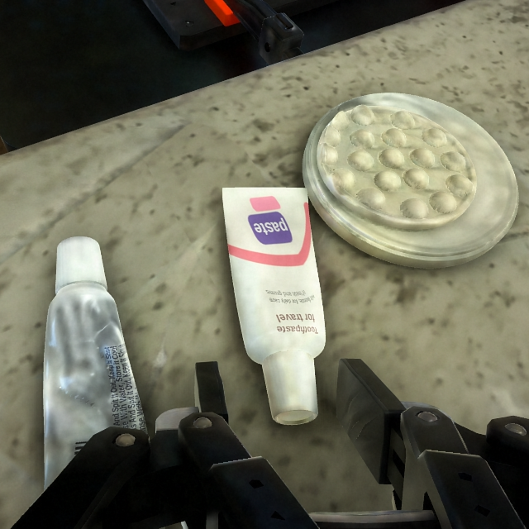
<question>Which horizontal and vertical shift centers the end effector on the white pink tube seen at (x=285, y=312)? In cm, please. Number only. Use signs: + is right and up.</question>
<answer>(0.4, 2.4)</answer>
<question>How far apart are the fingertips and point (x=364, y=316)? In cm, please. Number only.</question>
<answer>5.1</answer>
<question>If the jaws kept going straight ahead, would they pass within 2 cm of point (x=183, y=401)?</question>
<answer>no</answer>
<question>From the wrist cam's point of view, where is point (x=376, y=233) relative to the gripper's aim, horizontally and vertically? In cm, please. Number only. Positive means right and up.</question>
<answer>(4.7, 4.5)</answer>
<question>Estimate how much forward motion is left before the fingertips draw level with point (x=183, y=401). In cm, please. Number only.</question>
<answer>0.8</answer>
